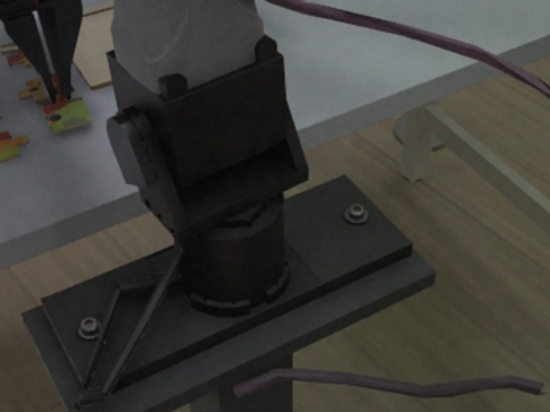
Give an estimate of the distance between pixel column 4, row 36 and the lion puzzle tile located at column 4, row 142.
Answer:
Close to 0.145 m.
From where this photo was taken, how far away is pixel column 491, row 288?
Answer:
About 1.508 m.
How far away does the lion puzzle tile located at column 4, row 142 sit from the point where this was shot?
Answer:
Close to 0.630 m.
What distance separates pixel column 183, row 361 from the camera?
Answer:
Roughly 0.489 m.
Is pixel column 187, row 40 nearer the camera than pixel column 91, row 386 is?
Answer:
yes
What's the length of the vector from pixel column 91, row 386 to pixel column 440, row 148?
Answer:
Close to 1.389 m.
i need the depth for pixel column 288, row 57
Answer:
Pixel column 288, row 57 sits about 0.708 m away.
